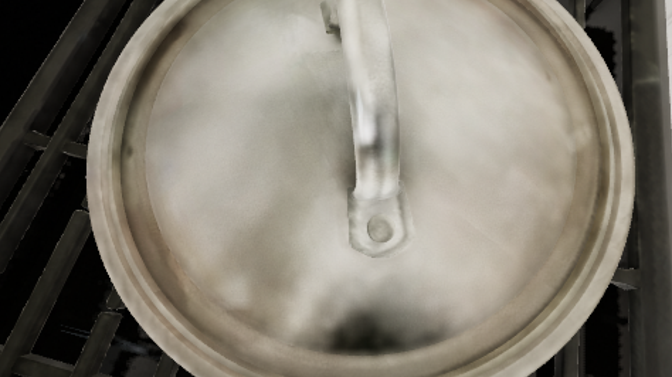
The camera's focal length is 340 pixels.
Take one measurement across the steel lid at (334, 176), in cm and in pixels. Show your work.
Real size: about 18.8 cm
Edges: (86, 176), (635, 176)
Size in pixels = 635 - 86 = 549 px
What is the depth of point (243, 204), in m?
0.110
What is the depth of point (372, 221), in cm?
10.4
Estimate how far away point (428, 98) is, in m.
0.118
